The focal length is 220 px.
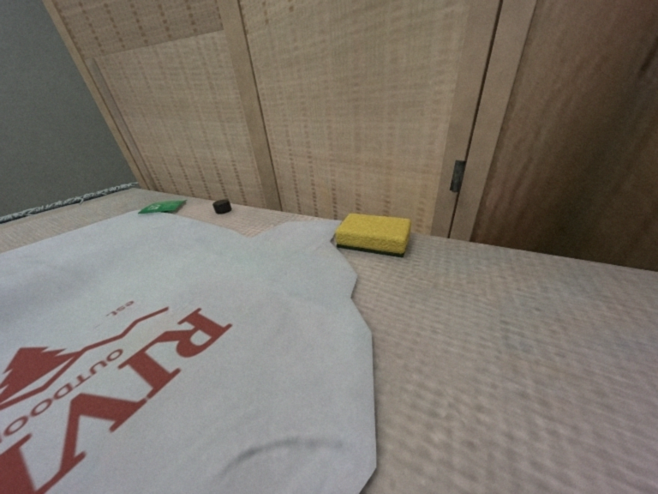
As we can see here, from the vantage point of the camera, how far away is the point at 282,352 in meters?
0.190

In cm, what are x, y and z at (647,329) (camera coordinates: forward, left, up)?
(18.7, -26.5, -6.9)

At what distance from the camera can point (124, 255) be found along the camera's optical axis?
36.0cm

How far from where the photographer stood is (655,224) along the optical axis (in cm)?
23.9

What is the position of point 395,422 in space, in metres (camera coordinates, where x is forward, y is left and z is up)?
(0.148, -0.044, -0.116)

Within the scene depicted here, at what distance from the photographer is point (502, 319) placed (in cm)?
20.8

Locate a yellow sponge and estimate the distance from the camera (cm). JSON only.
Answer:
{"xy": [394, 233], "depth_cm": 29.8}

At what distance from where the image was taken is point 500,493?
117 mm

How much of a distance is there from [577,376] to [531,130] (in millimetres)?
265

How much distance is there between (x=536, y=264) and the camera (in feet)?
0.883

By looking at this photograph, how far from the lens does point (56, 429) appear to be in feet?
0.511

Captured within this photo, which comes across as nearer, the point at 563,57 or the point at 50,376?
the point at 50,376

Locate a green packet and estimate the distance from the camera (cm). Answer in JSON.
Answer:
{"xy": [164, 206], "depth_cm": 54.0}

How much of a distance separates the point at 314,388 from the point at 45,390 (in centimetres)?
21.7

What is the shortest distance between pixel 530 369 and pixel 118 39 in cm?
101.0

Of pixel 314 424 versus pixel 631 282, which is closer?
pixel 314 424

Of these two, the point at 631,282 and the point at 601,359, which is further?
the point at 631,282

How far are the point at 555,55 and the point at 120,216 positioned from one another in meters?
0.790

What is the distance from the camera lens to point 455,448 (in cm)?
13.4
